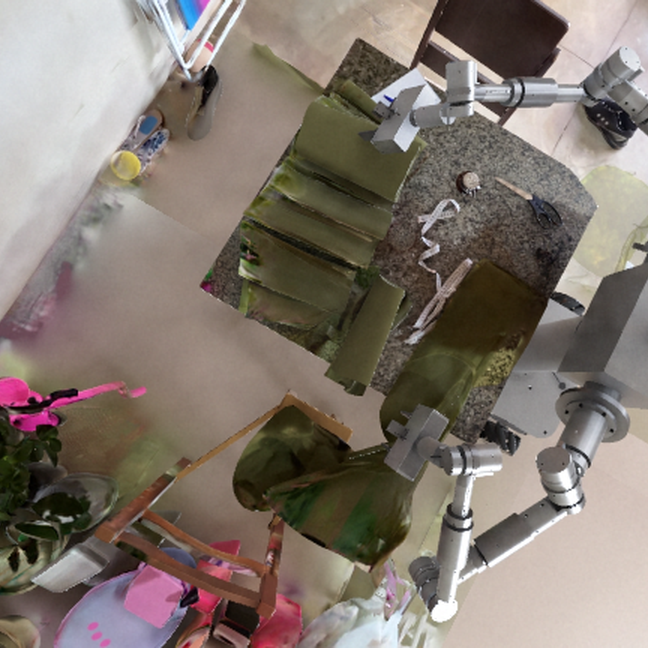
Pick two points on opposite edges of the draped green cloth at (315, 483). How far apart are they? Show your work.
Physical size ≈ 53.9 cm
Edges: (242, 453), (410, 522)
Apparent size = √((410 − 242)² + (522 − 453)²) = 182 px
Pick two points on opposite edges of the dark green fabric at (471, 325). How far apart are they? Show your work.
Physical size ≈ 25.8 cm
Edges: (445, 308), (520, 357)
Apparent size = √((520 − 445)² + (357 − 308)²) = 90 px
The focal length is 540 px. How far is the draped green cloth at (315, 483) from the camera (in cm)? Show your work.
Depth = focal length × physical size ÷ apparent size = 540 × 53.9 ÷ 182 = 159.9 cm
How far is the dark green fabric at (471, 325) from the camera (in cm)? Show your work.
Depth = focal length × physical size ÷ apparent size = 540 × 25.8 ÷ 90 = 154.8 cm
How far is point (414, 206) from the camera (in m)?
1.552
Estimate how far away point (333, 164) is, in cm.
135.1
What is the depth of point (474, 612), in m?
2.185
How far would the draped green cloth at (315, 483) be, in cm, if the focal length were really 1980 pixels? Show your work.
Depth = focal length × physical size ÷ apparent size = 1980 × 53.9 ÷ 182 = 586.4 cm
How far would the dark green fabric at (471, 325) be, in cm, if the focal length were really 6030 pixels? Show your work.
Depth = focal length × physical size ÷ apparent size = 6030 × 25.8 ÷ 90 = 1728.6 cm
